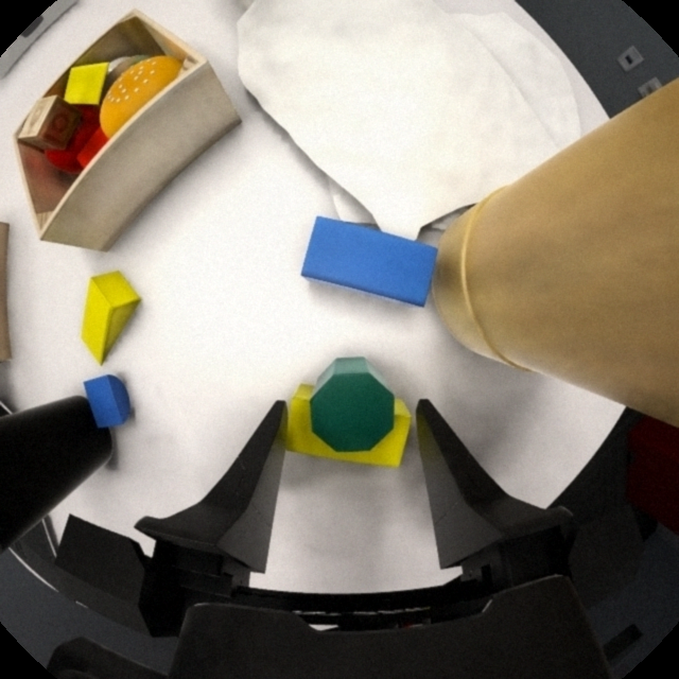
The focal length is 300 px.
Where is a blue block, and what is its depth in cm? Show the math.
Position in the image: (342, 258)
Edges: (307, 246), (431, 278)
Size in pixels = sqrt((431 - 307)^2 + (278 - 246)^2) = 128 px
Real size ≈ 6.0 cm
Distance = focal length * real size / size in pixels = 300 * 6.0 / 128 = 14.1 cm
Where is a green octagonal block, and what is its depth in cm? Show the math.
Position in the image: (354, 389)
Edges: (309, 404), (394, 404)
Size in pixels = 394 - 309 = 85 px
Real size ≈ 3.8 cm
Distance = focal length * real size / size in pixels = 300 * 3.8 / 85 = 13.4 cm
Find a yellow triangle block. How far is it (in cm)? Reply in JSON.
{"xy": [99, 330], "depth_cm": 15.8}
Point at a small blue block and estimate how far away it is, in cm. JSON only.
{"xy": [116, 410], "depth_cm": 16.1}
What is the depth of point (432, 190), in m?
0.14
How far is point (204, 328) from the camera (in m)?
0.17
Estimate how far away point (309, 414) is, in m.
0.14
